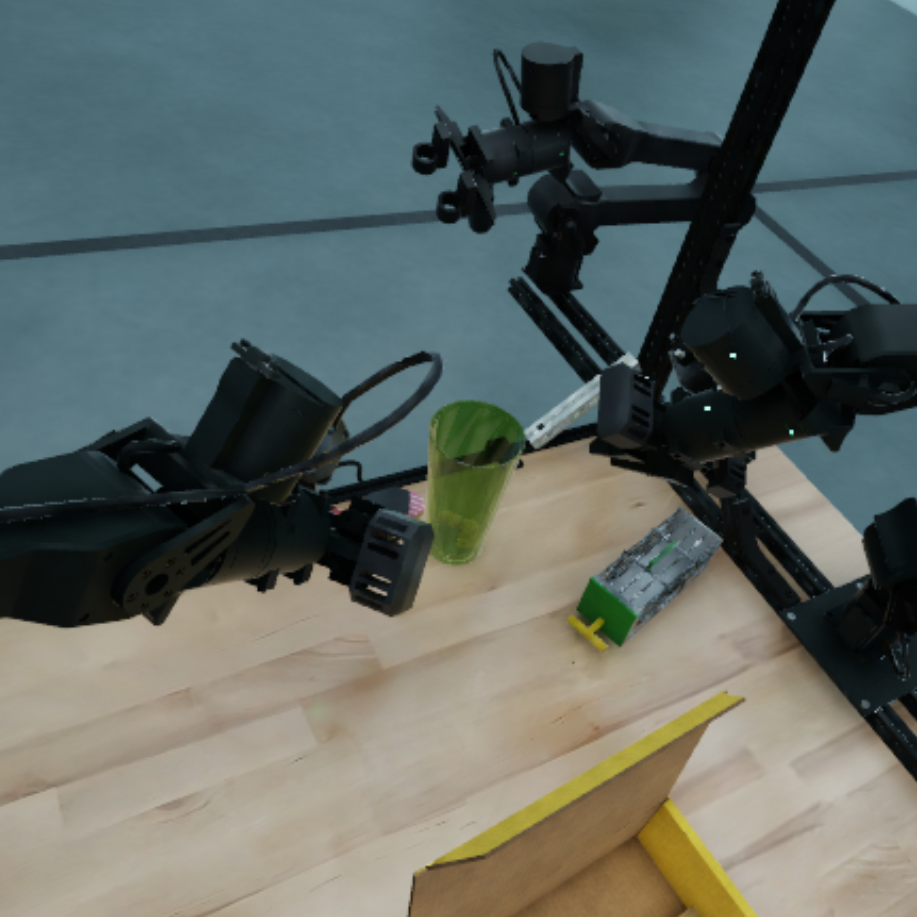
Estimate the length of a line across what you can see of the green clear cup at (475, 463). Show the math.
Physical size ≈ 16.5 cm
Edge pixels: (472, 561), (478, 400)
Size in pixels = √((478 − 472)² + (561 − 400)²) = 161 px
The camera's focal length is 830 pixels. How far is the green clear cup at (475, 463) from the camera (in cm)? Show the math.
Distance from the camera = focal length × physical size / size in pixels = 830 × 16.5 / 161 = 85.1 cm
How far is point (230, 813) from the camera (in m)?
0.645
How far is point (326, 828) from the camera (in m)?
0.651
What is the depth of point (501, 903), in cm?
56.5
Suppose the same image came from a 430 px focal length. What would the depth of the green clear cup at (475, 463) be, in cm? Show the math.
Distance from the camera = focal length × physical size / size in pixels = 430 × 16.5 / 161 = 44.1 cm
